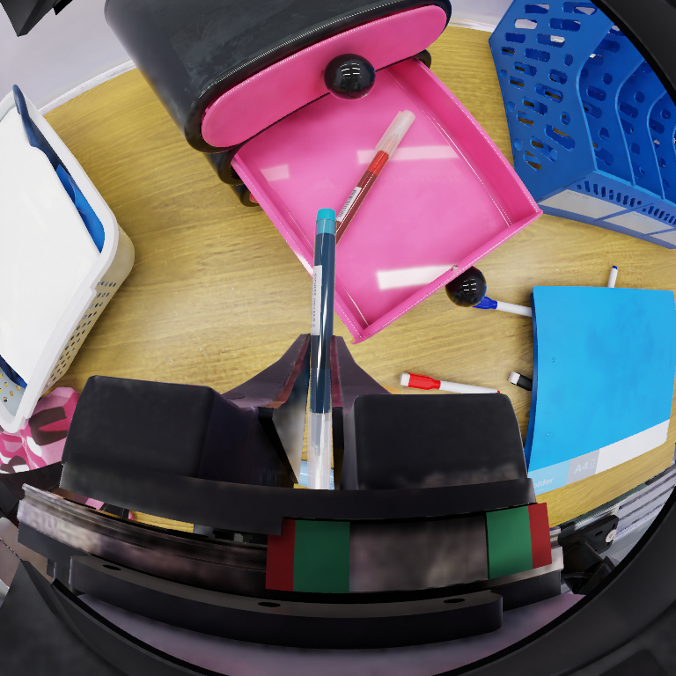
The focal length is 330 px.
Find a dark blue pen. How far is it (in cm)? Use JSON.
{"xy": [320, 250], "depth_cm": 14.7}
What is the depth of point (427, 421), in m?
0.04
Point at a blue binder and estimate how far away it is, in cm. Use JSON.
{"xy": [606, 370], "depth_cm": 30.2}
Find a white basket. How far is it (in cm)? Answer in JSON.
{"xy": [110, 268], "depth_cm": 23.9}
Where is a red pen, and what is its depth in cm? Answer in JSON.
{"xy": [343, 215], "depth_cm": 22.6}
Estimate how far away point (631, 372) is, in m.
0.31
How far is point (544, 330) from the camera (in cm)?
29.3
